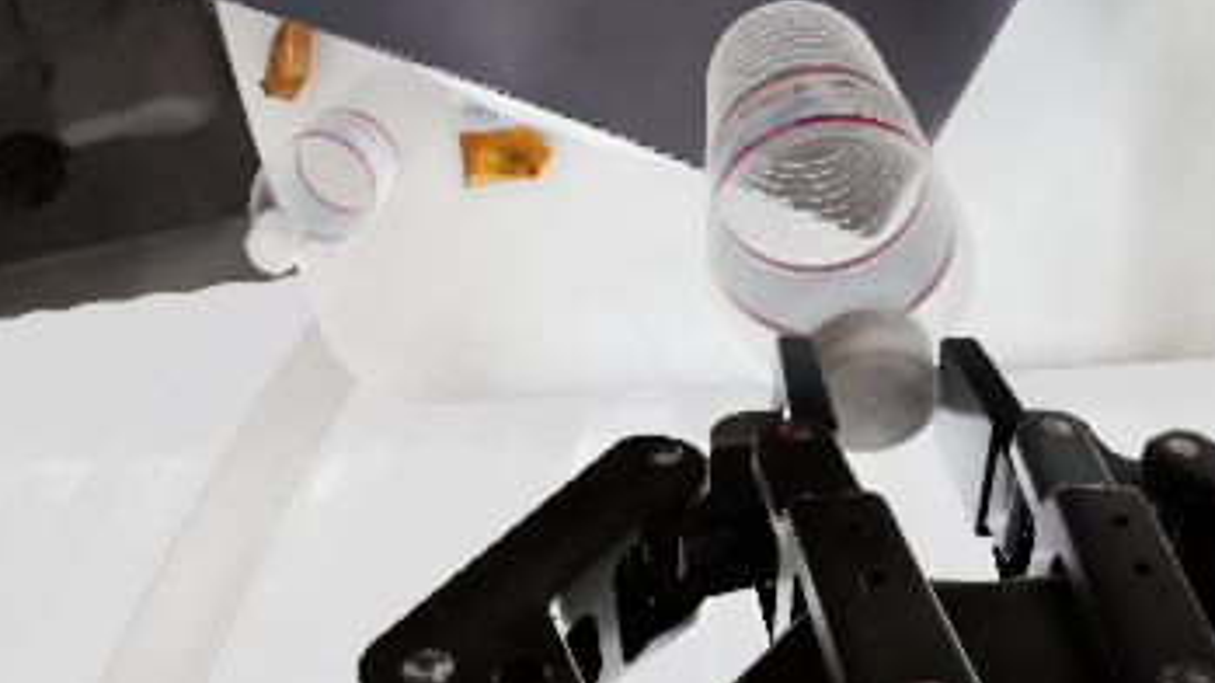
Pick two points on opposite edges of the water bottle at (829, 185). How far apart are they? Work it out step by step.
Actual span: about 5.6 cm
Edges: (707, 203), (939, 169)
Apparent span = sqrt((939 - 707)^2 + (203 - 169)^2) = 234 px
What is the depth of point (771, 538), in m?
0.12
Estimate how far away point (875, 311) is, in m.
0.17
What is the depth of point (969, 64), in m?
0.32
